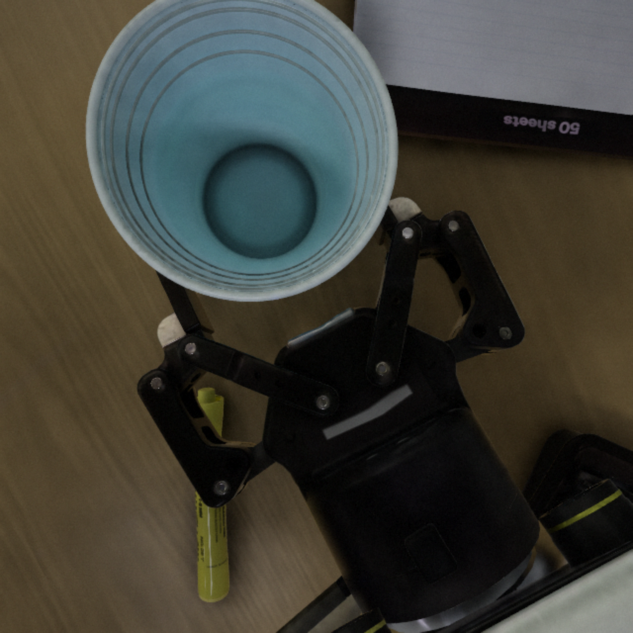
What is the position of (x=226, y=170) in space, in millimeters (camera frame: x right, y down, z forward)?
(-49, -81, 254)

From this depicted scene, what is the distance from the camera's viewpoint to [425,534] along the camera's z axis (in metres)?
0.140

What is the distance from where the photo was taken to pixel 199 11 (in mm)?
143

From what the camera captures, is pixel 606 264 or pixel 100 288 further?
pixel 606 264

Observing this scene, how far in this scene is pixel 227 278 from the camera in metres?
0.161

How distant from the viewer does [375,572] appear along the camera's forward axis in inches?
5.87

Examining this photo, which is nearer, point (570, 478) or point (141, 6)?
point (141, 6)

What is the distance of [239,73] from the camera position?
0.179m

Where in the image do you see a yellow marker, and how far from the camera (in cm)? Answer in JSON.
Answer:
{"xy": [212, 555], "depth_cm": 25.7}

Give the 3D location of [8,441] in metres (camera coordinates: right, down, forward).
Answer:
(-0.173, 0.070, 0.258)

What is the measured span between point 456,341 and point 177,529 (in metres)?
0.200

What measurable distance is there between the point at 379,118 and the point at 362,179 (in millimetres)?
24

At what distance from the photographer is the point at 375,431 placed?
175mm

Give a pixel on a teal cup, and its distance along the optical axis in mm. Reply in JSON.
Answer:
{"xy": [254, 159], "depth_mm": 254}

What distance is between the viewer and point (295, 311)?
10.48 inches

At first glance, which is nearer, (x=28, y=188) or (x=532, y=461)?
(x=28, y=188)

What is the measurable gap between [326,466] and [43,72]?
246 millimetres

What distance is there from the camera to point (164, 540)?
0.892 ft

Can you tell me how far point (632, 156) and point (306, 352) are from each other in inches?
9.19
